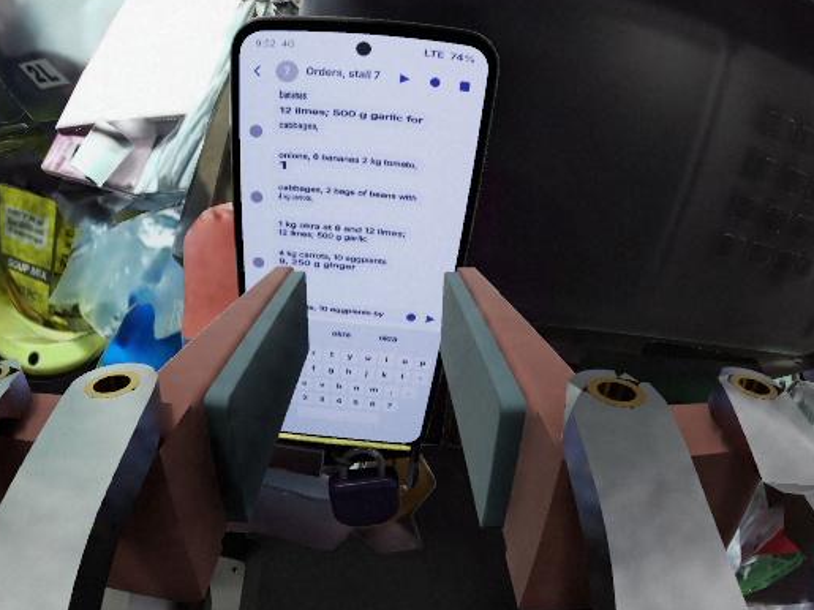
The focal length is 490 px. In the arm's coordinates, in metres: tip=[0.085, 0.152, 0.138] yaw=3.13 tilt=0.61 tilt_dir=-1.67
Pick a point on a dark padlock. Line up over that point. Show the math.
Dark padlock: pixel (358, 493)
Where the gripper would land: (366, 365)
Gap right in the picture ≈ -0.001 m
Gap up in the picture ≈ -0.051 m
Picture right, in the arm's axes = (cos(yaw), sin(yaw)) = (cos(3.13), sin(3.13)) = (-1.000, 0.012)
Picture up, in the arm's axes = (-sin(yaw), cos(yaw)) = (-0.012, -1.000)
Move = gap right × picture right + gap up × picture up = -0.001 × (-1.000, 0.012) + (-0.051) × (-0.012, -1.000) = (0.002, 0.051) m
New position = tip + move = (0.085, 0.152) + (0.002, 0.051) = (0.087, 0.203) m
Distance to move = √(0.002² + 0.051²) = 0.051 m
Already lined up (within 0.02 m)? 0.051 ≥ 0.02, so no
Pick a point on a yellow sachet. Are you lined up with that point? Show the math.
Yellow sachet: pixel (21, 231)
Where the gripper would land: (366, 365)
Gap right in the picture ≈ -0.313 m
Gap up in the picture ≈ 0.140 m
Picture right, in the arm's axes = (cos(yaw), sin(yaw)) = (cos(3.13), sin(3.13)) = (-1.000, 0.012)
Picture up, in the arm's axes = (-sin(yaw), cos(yaw)) = (-0.012, -1.000)
Move = gap right × picture right + gap up × picture up = -0.313 × (-1.000, 0.012) + 0.140 × (-0.012, -1.000) = (0.311, -0.144) m
New position = tip + move = (0.085, 0.152) + (0.311, -0.144) = (0.396, 0.008) m
Distance to move = √(0.311² + (-0.144)²) = 0.343 m
Lined up (within 0.02 m)? 0.343 ≥ 0.02, so no
